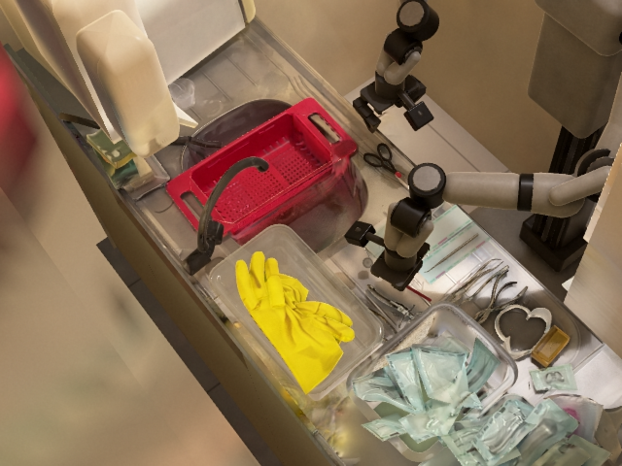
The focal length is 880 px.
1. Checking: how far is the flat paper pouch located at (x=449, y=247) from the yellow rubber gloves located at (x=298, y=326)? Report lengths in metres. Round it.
0.4 metres
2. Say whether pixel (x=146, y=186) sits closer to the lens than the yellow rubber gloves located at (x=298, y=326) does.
nope
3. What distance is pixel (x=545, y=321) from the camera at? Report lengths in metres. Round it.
1.6 metres
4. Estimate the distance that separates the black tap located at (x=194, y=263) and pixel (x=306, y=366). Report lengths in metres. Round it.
0.3 metres
